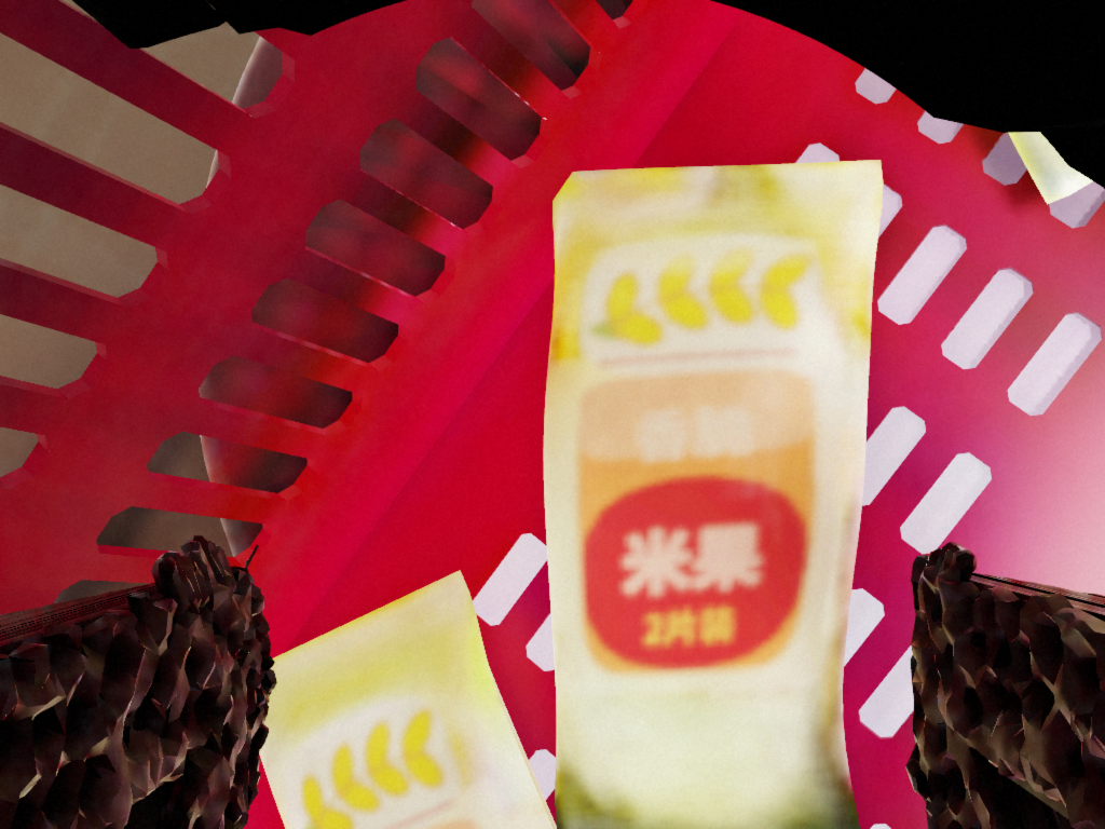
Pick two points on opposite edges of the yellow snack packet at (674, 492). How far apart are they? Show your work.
Real size ≈ 4.4 cm
Edges: (543, 488), (862, 499)
Size in the image = √((862 − 543)² + (499 − 488)²) = 319 px
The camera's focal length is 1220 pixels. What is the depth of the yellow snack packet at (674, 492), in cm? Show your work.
Depth = focal length × real size ÷ size in the image = 1220 × 4.4 ÷ 319 = 16.8 cm
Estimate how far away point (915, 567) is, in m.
0.103
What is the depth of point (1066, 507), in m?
0.173
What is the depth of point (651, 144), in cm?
19.5
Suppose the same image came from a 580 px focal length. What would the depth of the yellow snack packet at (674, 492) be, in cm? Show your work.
Depth = focal length × real size ÷ size in the image = 580 × 4.4 ÷ 319 = 8.0 cm
